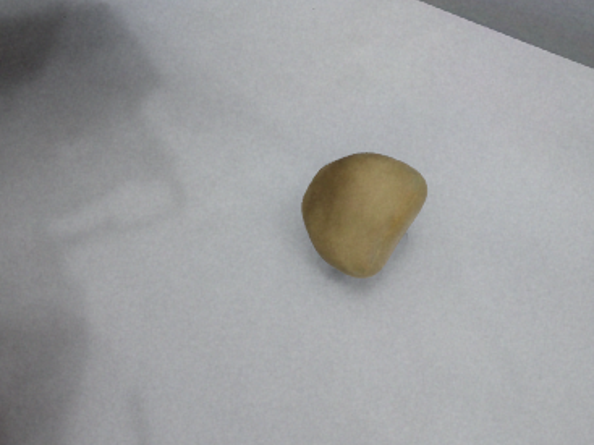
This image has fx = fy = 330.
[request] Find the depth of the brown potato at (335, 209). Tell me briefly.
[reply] The camera is separated from the brown potato at (335, 209) by 14.0 cm.
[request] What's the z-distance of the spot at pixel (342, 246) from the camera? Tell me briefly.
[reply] The distance between the lens and the spot at pixel (342, 246) is 14.1 cm.
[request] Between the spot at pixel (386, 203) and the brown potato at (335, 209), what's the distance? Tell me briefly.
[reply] Straight-line distance, the spot at pixel (386, 203) to the brown potato at (335, 209): 2.1 cm.
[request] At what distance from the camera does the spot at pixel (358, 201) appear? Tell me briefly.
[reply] From the lens, the spot at pixel (358, 201) is about 13.5 cm away.
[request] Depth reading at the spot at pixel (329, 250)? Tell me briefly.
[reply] From where the picture was taken, the spot at pixel (329, 250) is about 14.8 cm away.
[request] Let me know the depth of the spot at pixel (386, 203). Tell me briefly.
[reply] From where the picture was taken, the spot at pixel (386, 203) is about 13.1 cm away.
